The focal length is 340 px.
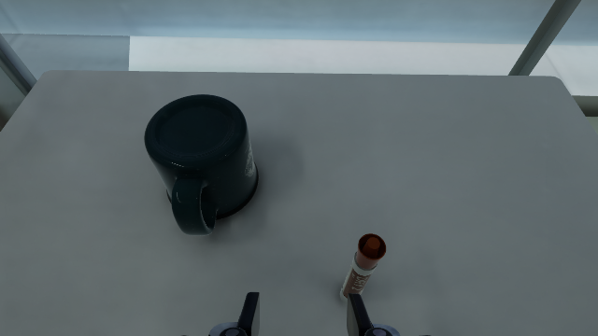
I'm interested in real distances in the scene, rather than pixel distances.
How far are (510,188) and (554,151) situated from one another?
93 mm

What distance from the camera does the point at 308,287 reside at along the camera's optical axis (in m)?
0.329

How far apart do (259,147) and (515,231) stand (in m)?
0.301

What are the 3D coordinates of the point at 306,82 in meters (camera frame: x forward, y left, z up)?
(0.502, -0.010, 0.125)

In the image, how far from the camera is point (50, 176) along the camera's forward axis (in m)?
0.400

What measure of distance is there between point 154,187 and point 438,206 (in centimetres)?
32.1

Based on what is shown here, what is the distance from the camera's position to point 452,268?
0.341 metres

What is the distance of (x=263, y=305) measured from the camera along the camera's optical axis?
12.54 inches

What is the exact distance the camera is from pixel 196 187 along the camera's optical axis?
0.963 feet

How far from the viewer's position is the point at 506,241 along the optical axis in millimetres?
359

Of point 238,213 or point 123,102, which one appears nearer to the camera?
point 238,213

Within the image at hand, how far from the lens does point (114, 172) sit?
0.405 m

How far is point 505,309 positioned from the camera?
1.047ft

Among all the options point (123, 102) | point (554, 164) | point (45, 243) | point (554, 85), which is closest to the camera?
point (45, 243)

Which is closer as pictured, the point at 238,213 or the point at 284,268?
the point at 284,268

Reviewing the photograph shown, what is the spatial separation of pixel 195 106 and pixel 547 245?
387 mm

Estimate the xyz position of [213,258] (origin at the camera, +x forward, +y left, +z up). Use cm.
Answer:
(34.5, 8.6, -9.0)

